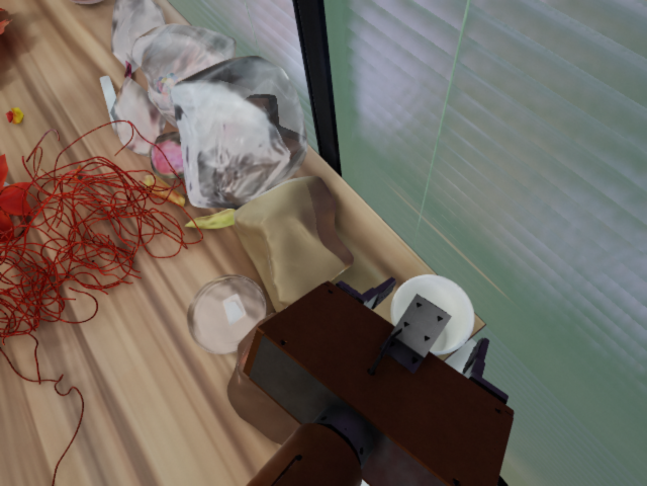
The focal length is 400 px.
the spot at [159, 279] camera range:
18.9 inches.
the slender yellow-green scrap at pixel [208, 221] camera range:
19.7 inches.
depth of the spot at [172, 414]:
16.2 inches.
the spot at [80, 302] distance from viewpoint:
18.8 inches.
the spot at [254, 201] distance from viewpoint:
18.0 inches.
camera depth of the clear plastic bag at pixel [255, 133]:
18.0 inches.
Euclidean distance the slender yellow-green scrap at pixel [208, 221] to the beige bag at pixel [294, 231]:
5.4 inches.
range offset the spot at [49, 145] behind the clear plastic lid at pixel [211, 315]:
5.6 inches.
